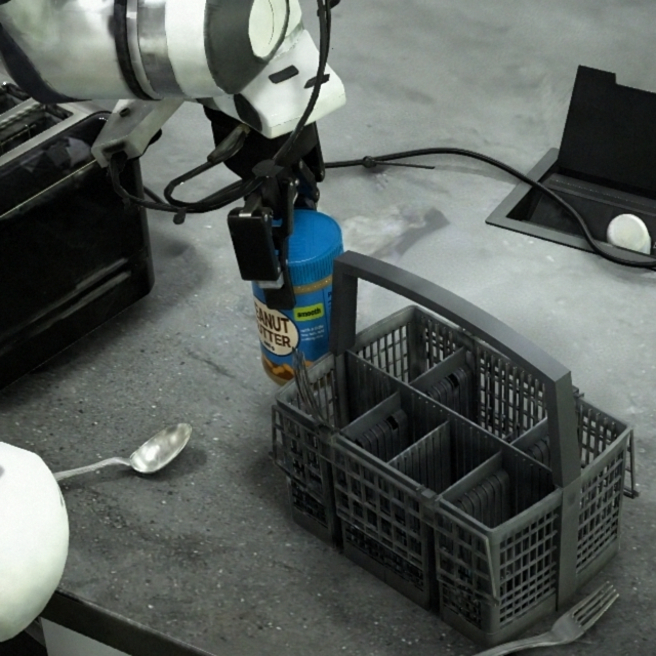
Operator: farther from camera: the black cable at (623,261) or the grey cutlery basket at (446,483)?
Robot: the black cable
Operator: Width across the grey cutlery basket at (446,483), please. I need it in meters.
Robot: around 0.26 m
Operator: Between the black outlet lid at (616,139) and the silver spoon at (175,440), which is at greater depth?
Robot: the black outlet lid
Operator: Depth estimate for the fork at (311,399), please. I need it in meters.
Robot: around 1.47 m
